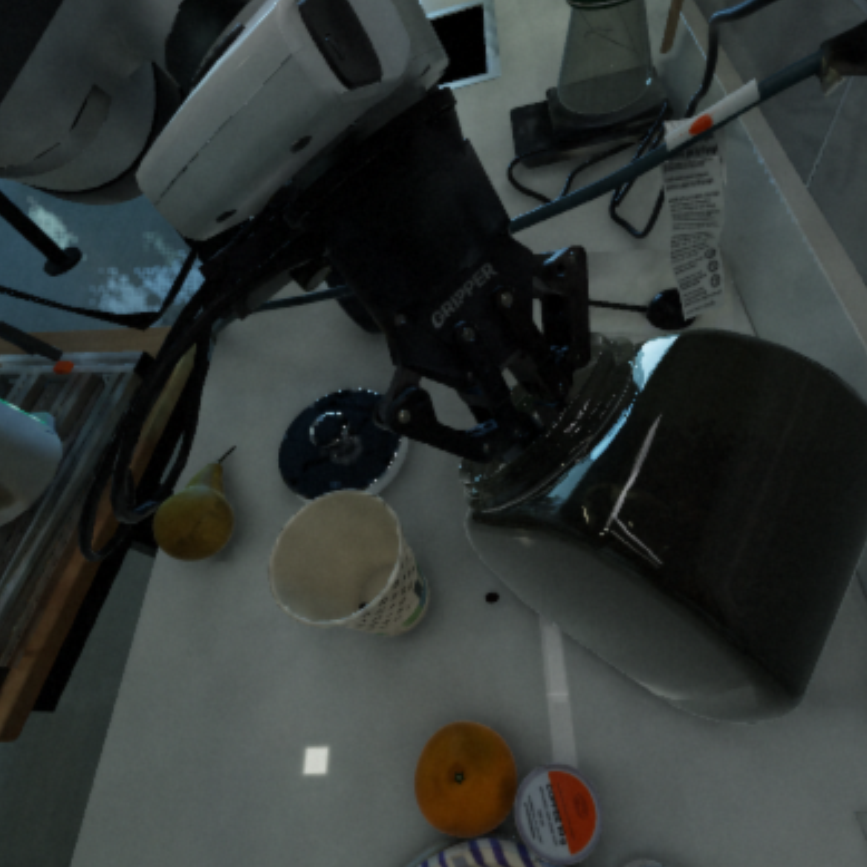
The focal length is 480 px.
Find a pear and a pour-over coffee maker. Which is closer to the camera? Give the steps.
Pear: at (177, 520), depth: about 40.0 cm
Pour-over coffee maker: at (609, 56), depth: about 54.2 cm
Comparison: 40.0 < 54.2
Closer: pear
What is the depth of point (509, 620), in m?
0.369
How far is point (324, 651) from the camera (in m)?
0.388
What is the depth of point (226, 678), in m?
0.395
